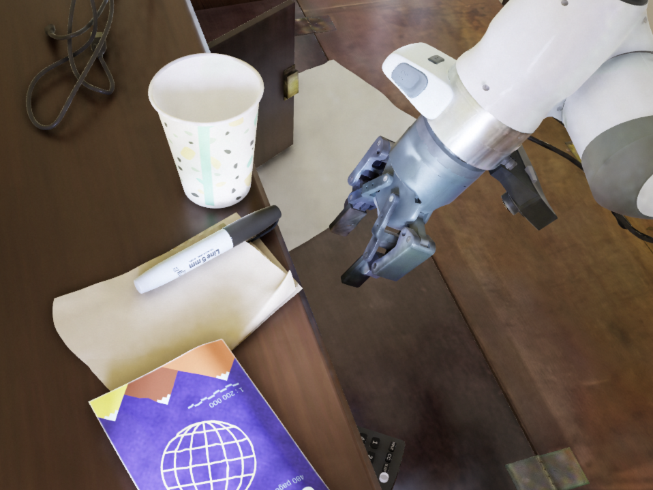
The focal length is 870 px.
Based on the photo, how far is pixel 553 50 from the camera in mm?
656

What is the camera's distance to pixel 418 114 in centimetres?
124.8

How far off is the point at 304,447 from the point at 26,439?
19.5cm

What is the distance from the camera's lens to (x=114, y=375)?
645 mm

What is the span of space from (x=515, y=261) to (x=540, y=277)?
3.6 cm

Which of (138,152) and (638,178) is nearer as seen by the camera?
(638,178)

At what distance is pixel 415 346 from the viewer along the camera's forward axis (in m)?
0.98

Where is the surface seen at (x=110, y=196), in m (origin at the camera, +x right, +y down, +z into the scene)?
(-0.189, -0.042, 0.765)

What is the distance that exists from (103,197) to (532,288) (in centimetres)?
53.3

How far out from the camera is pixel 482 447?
0.90 metres

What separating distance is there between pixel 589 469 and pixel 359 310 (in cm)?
30.1

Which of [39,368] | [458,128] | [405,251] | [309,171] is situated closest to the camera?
[39,368]

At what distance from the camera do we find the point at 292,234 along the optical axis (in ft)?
3.55

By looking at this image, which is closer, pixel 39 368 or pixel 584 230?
pixel 39 368

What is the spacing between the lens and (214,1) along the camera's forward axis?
139.1 centimetres

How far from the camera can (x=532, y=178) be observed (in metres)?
0.77

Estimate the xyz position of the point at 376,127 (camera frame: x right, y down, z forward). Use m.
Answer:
(0.070, -0.163, 1.219)
